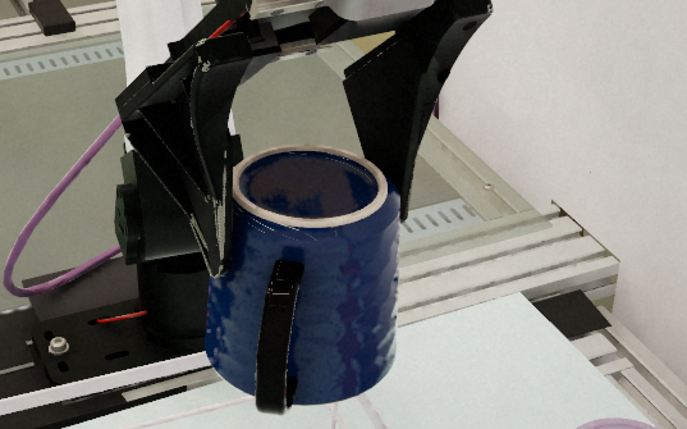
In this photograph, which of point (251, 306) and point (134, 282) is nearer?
point (251, 306)

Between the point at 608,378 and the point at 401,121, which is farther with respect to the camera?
the point at 608,378

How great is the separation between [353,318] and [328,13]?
0.431 feet

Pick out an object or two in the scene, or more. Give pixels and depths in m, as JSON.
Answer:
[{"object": "dark blue mug", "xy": [342, 218], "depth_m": 0.550}]

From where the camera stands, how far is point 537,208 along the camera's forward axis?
3.385 ft

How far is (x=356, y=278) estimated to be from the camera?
0.56 metres

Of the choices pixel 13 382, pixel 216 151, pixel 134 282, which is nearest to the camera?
pixel 216 151

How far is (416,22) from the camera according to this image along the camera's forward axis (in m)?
0.56

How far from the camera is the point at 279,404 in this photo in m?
0.54

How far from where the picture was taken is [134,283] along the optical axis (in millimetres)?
928

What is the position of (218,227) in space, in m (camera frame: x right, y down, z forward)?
(-0.052, 0.005, 0.547)

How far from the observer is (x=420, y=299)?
36.55 inches

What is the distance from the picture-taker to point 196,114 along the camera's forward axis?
505 mm

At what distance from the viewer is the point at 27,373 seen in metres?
0.85

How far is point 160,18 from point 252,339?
11.02 inches

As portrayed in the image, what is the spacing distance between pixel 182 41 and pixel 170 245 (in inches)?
9.56

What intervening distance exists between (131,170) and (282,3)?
1.010 ft

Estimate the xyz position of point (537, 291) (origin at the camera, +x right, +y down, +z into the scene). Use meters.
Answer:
(0.140, 0.055, 0.947)
